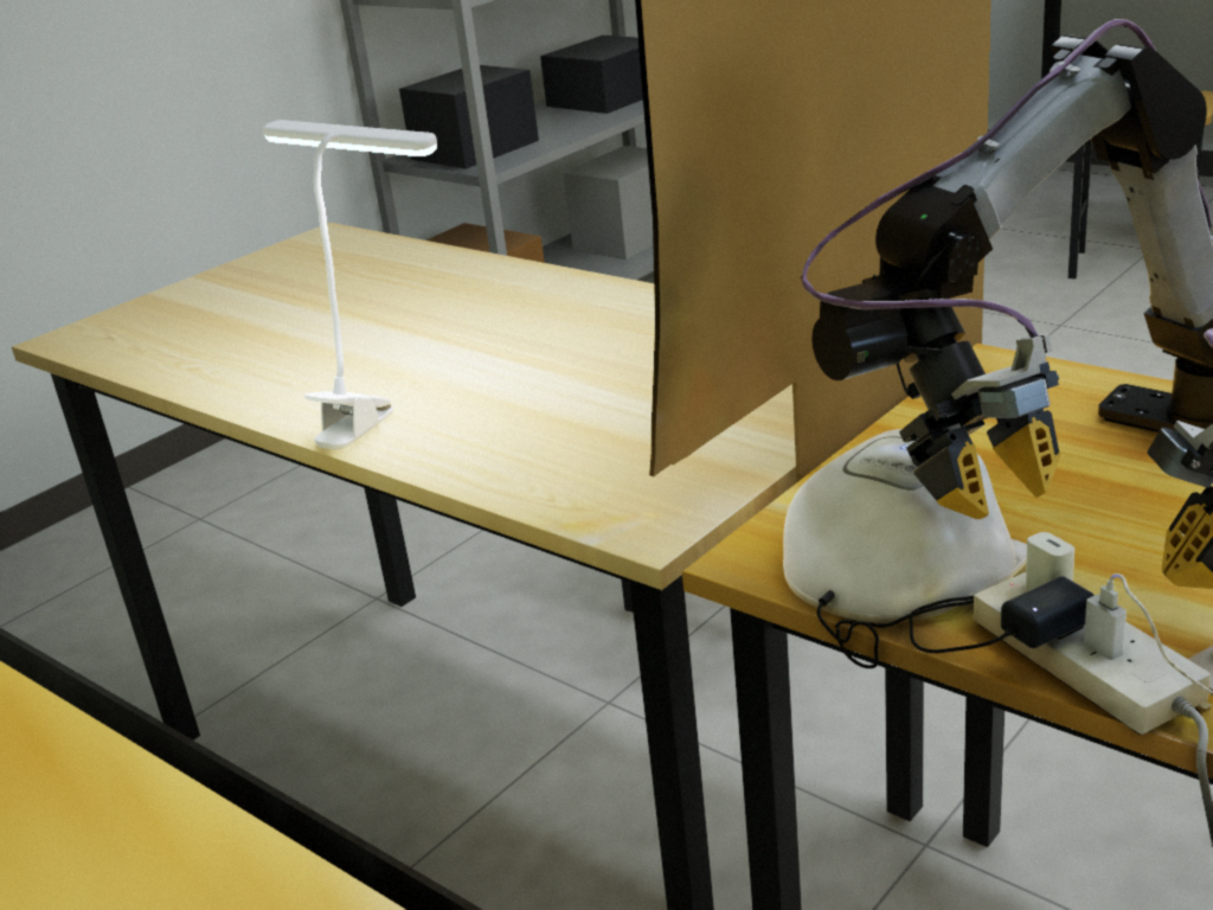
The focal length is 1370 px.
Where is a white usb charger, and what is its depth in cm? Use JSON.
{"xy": [1109, 628], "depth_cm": 106.9}
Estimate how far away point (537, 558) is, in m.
2.770
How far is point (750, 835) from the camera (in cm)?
146.9
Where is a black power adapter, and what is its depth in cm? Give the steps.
Location: (1061, 602)
Endpoints: (1008, 631), (1092, 593)
Apparent size = √((1092 − 1008)² + (631 − 593)²) = 92 px
True size ≈ 7.6 cm
Distance from the camera = focal length × true size ÷ apparent size = 1370 × 7.6 ÷ 92 = 113.2 cm
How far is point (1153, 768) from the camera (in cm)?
206.3
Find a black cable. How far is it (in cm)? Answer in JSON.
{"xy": [918, 610], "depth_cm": 119.2}
